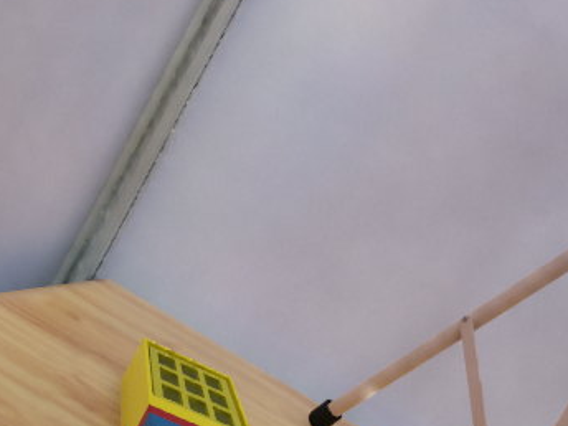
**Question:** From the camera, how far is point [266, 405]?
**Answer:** Approx. 59.6 centimeters

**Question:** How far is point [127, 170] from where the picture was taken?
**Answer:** Approx. 72.5 centimeters

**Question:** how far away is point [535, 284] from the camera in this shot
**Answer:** Approx. 50.2 centimeters

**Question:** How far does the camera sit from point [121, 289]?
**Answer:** Approx. 70.5 centimeters

